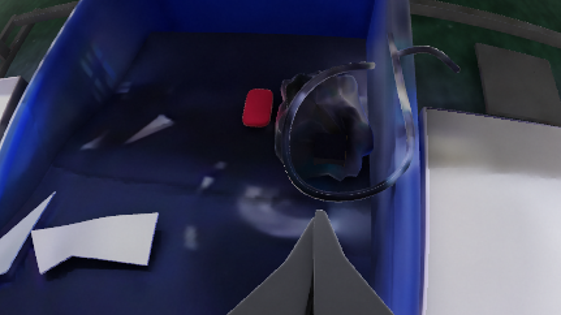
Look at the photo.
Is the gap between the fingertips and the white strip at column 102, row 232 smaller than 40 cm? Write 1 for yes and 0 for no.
1
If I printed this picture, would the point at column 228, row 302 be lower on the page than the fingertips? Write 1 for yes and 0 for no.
1
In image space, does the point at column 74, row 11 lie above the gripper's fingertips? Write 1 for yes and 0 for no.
1
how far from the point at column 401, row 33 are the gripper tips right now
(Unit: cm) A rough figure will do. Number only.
23
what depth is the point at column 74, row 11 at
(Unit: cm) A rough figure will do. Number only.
32
